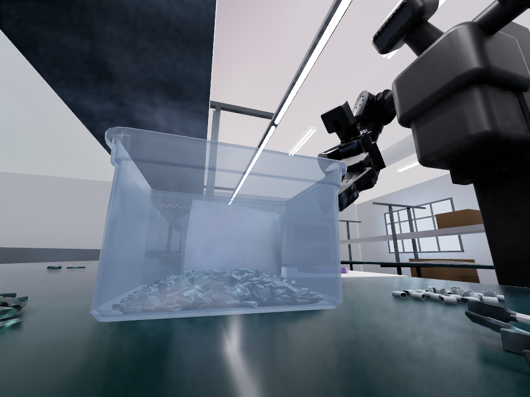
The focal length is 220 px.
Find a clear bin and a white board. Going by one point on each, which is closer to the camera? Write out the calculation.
Clear bin: at (160, 228), depth ~ 14.8 cm
White board: at (380, 276), depth ~ 50.0 cm
Compare the depths: 14.8 < 50.0
Closer: clear bin
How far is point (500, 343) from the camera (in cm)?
10.8
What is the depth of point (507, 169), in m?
0.542
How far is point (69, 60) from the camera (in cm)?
38.5
